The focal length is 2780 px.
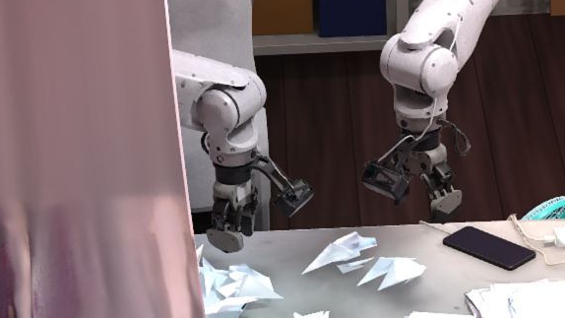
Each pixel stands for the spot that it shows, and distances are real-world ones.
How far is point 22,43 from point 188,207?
330 millimetres

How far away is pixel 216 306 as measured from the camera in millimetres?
4331

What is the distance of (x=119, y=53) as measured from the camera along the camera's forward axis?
376.5 cm

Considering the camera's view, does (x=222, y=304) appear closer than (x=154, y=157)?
No

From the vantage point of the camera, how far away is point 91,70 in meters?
3.778

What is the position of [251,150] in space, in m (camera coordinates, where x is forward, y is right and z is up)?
(4.338, -0.048, 0.014)

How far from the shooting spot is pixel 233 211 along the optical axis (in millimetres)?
4377

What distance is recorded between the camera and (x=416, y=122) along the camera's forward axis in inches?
164.99

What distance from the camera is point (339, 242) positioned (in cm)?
452.9

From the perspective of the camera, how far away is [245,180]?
4364 millimetres

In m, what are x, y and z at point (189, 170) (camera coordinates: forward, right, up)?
(4.642, -0.155, -0.020)

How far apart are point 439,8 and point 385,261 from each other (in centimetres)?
46.0

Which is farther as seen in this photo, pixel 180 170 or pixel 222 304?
pixel 222 304

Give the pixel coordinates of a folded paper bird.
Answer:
(335,249)

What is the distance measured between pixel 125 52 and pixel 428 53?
22.64 inches

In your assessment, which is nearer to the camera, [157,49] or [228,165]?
[157,49]

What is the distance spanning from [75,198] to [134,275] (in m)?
0.146

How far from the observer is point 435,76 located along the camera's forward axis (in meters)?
4.140

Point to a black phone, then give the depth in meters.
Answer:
[509,255], 4.510 meters
